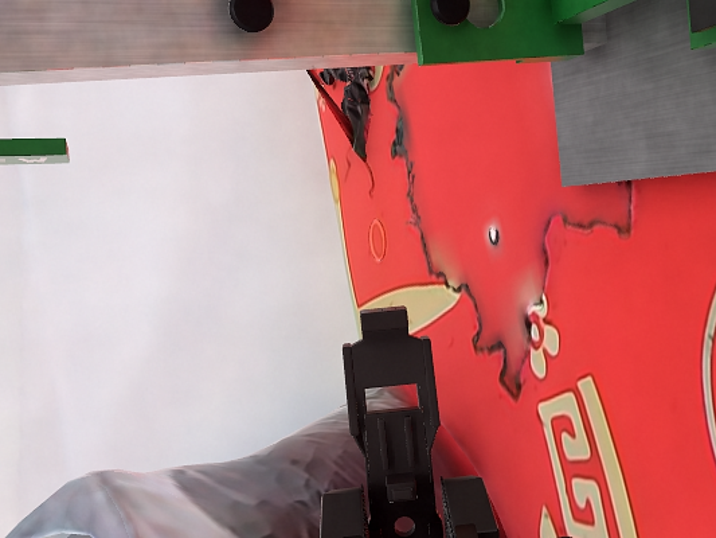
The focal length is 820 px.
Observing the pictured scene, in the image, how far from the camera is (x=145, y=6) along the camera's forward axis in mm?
250

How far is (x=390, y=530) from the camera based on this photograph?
17.2 centimetres

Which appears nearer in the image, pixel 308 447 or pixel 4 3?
pixel 4 3

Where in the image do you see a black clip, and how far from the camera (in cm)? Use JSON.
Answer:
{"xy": [387, 443], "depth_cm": 17.1}

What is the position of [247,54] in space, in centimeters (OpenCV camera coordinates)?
(-3.5, -6.8, 26.0)

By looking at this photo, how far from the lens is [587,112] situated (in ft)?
1.041

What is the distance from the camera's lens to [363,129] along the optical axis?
0.589 m

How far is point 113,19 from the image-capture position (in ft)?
0.812

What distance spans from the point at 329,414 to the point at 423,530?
0.373 metres

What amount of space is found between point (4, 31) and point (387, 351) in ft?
0.502

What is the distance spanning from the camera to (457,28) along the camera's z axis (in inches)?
10.86

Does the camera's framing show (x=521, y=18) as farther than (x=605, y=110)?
No

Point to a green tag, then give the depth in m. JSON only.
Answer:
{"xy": [49, 148], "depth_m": 0.240}

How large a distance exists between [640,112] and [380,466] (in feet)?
0.585

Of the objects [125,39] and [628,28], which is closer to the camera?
[125,39]

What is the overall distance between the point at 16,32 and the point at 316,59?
9.1 centimetres

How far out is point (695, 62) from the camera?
0.258 meters

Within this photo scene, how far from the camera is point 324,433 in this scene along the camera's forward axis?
496mm

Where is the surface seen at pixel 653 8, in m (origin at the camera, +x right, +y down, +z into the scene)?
(0.100, -0.088, 0.274)
